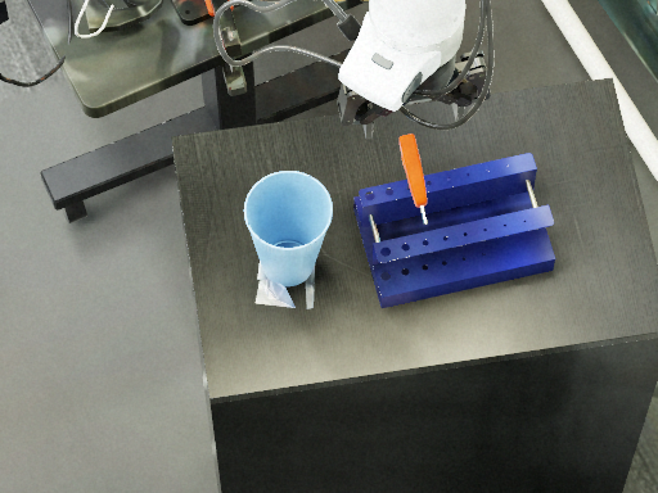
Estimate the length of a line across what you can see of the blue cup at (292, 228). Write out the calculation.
Physical span ≈ 8.6 cm
Edge pixels: (244, 210), (322, 240)
Span in pixels = sqrt((322 - 244)^2 + (240 - 210)^2) = 84 px
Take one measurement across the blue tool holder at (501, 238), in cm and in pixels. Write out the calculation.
Physical span ≈ 20.9 cm
Edge pixels: (365, 250), (549, 209)
Span in pixels = sqrt((549 - 365)^2 + (250 - 209)^2) = 189 px
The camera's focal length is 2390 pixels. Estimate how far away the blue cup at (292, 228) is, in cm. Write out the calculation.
Distance from the camera = focal length * physical span / span in pixels = 2390 * 8.6 / 84 = 244.7 cm
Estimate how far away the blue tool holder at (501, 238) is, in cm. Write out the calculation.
Distance from the camera = focal length * physical span / span in pixels = 2390 * 20.9 / 189 = 264.3 cm
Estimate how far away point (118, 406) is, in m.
3.522
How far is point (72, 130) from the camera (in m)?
3.724
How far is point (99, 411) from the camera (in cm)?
351.8
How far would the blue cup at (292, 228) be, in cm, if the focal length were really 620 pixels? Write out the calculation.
Distance from the camera = focal length * physical span / span in pixels = 620 * 8.6 / 84 = 63.5 cm
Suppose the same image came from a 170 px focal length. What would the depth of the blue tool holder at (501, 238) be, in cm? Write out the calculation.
Distance from the camera = focal length * physical span / span in pixels = 170 * 20.9 / 189 = 18.8 cm
